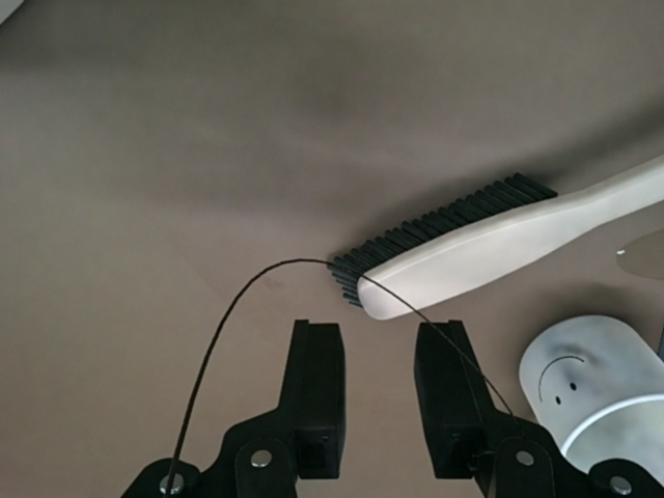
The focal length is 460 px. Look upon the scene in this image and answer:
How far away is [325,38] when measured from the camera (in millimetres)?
243

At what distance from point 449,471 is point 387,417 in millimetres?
251

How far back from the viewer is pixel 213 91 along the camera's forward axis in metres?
0.258

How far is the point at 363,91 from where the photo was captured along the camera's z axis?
0.254 meters

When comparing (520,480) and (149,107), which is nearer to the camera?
(520,480)

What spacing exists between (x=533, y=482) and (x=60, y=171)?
29.3 cm

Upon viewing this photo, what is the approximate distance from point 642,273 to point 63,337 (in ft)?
1.315

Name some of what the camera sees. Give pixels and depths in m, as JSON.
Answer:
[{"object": "white brush", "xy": [475, 259], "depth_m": 0.247}]

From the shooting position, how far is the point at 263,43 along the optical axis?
0.806ft

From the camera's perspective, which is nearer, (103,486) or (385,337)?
(385,337)

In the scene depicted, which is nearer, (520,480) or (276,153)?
(520,480)

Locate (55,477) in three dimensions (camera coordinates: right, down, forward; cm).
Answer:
(-23.5, 19.5, 40.4)

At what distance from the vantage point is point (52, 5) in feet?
0.796

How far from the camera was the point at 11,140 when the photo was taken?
27.5cm

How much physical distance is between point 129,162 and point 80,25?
7.3 centimetres

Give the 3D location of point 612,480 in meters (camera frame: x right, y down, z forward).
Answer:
(0.059, 0.049, 0.094)

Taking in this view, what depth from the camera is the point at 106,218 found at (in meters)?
0.294

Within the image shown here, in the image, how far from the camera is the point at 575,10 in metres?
0.232
